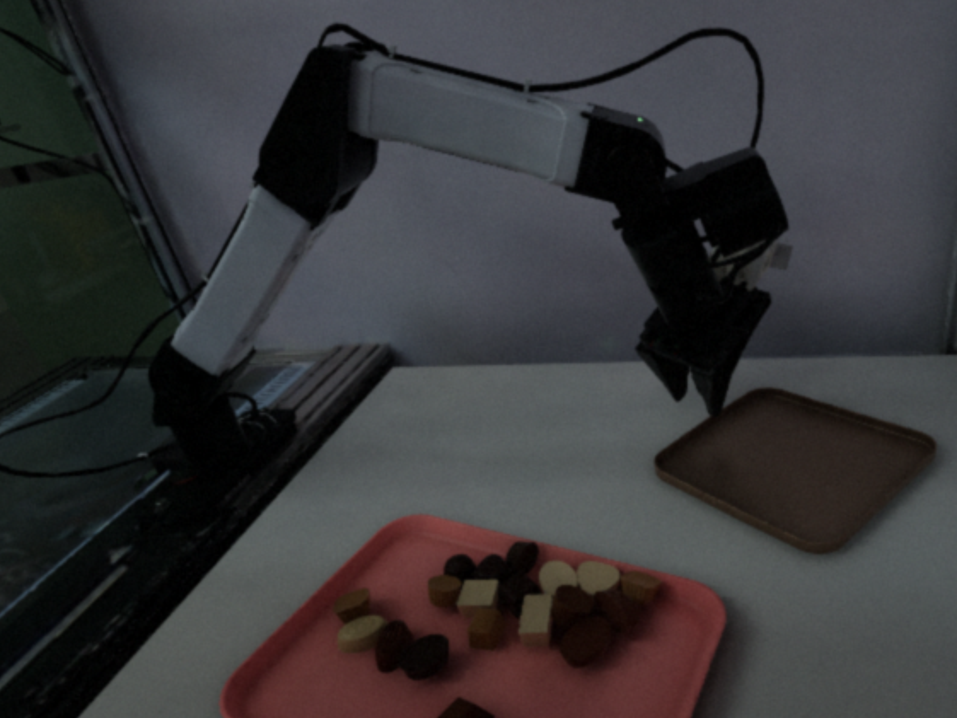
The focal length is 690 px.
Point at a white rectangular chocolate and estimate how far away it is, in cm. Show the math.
Pixel: (533, 607)
Opposite edges: (535, 595), (535, 646)
Size in pixels = 646 − 595 = 51 px
Physical size ≈ 3.7 cm
Depth = focal length × physical size ÷ size in pixels = 690 × 3.7 ÷ 51 = 50.1 cm
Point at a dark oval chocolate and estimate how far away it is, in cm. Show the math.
Pixel: (427, 659)
Opposite edges: (400, 669), (448, 646)
Size in pixels = √((448 − 400)² + (669 − 646)²) = 53 px
Physical size ≈ 3.4 cm
Depth = focal length × physical size ÷ size in pixels = 690 × 3.4 ÷ 53 = 44.3 cm
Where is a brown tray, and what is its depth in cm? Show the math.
Pixel: (742, 454)
Opposite edges: (680, 436), (890, 500)
Size in pixels = √((890 − 680)² + (500 − 436)²) = 220 px
Physical size ≈ 19.8 cm
Depth = focal length × physical size ÷ size in pixels = 690 × 19.8 ÷ 220 = 62.1 cm
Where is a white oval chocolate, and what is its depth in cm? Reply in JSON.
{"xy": [362, 633], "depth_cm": 50.7}
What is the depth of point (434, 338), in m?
0.999
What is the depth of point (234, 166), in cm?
92.9
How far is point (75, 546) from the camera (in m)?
0.681
